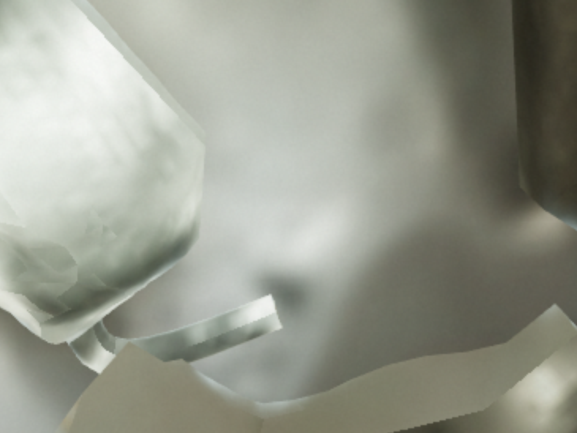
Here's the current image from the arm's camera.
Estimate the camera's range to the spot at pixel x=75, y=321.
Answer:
about 6.2 cm
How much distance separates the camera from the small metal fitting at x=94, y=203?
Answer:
about 5.5 cm
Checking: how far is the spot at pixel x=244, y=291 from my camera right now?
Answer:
about 9.7 cm
